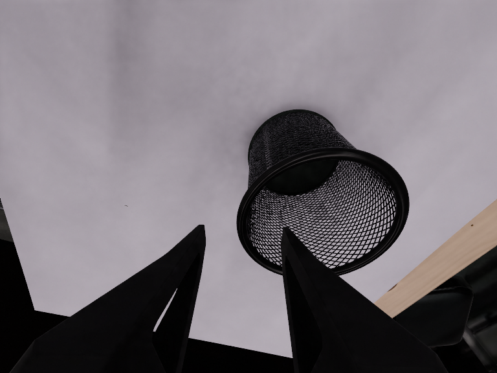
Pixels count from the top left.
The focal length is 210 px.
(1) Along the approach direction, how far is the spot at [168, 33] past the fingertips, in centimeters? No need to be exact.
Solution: approx. 10 centimeters
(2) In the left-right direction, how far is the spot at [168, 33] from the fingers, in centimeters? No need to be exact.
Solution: left 6 centimeters
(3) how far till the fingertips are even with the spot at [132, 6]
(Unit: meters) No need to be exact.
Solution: approx. 0.10 meters
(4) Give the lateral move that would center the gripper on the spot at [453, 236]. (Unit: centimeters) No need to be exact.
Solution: right 27 centimeters
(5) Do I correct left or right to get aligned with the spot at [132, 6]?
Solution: left
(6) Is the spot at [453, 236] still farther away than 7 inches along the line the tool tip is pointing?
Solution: nope
